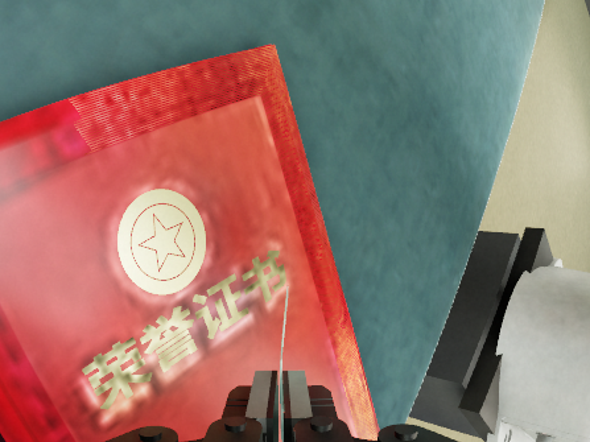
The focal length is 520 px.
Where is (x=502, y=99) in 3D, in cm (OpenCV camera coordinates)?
(15.8, -9.6, 37.3)

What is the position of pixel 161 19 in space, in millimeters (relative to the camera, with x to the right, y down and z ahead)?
(-47, -72, 172)

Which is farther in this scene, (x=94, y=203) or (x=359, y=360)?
(x=359, y=360)

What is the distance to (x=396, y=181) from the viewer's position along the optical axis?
273 mm

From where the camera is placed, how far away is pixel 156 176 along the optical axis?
0.164 meters

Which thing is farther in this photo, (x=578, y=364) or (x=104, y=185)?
(x=578, y=364)

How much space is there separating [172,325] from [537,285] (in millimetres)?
308

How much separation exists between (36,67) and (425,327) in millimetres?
251

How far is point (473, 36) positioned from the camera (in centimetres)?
33.8

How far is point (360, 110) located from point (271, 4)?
0.232ft

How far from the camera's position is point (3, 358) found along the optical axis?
5.05 inches

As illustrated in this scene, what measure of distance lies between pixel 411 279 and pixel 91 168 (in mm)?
194

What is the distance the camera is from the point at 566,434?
1.069 feet

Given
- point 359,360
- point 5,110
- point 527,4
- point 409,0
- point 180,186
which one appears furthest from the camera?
point 527,4

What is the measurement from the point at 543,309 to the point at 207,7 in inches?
12.29

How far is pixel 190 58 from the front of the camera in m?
0.181

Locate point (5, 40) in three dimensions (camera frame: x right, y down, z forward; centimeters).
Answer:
(-8.6, -5.6, 13.4)

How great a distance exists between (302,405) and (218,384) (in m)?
0.069

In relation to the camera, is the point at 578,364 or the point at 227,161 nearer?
the point at 227,161

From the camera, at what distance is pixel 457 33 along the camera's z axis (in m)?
0.321

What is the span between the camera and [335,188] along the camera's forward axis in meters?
0.239

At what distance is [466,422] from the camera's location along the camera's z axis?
1.388ft

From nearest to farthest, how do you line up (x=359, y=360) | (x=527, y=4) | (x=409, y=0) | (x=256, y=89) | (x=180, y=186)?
(x=180, y=186) < (x=256, y=89) < (x=359, y=360) < (x=409, y=0) < (x=527, y=4)
